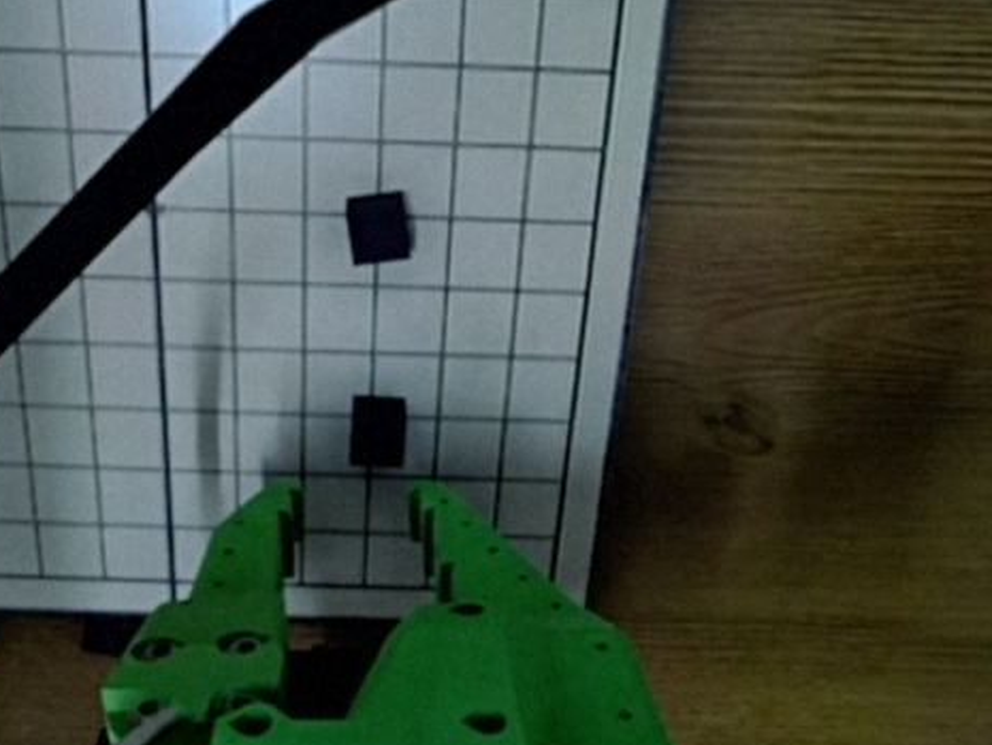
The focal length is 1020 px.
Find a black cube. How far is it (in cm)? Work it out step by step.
Position in the image: (382, 413)
Opposite edges: (376, 464), (380, 397)
Size in pixels = √((380 − 376)² + (464 − 397)²) = 67 px
Real size ≈ 1.4 cm
Distance from the camera = focal length × real size / size in pixels = 1020 × 1.4 / 67 = 21.3 cm
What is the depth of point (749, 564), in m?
0.241
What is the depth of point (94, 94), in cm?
18.5
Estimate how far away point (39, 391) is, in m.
0.207
